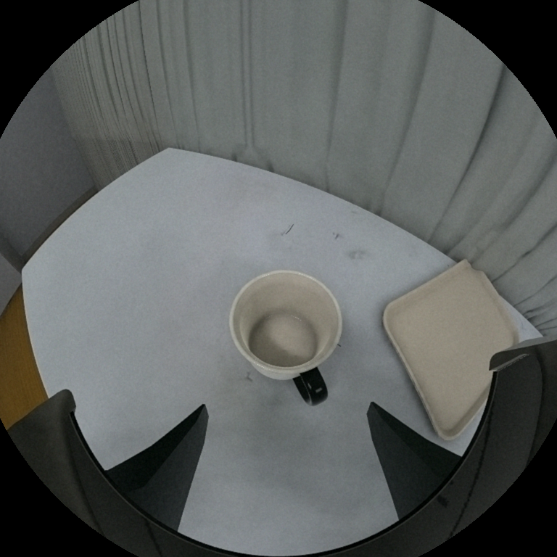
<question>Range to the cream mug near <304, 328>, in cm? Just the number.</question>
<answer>21.1</answer>
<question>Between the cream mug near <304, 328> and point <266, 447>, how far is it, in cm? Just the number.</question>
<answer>12.3</answer>
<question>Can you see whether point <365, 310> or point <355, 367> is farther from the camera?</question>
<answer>point <365, 310></answer>
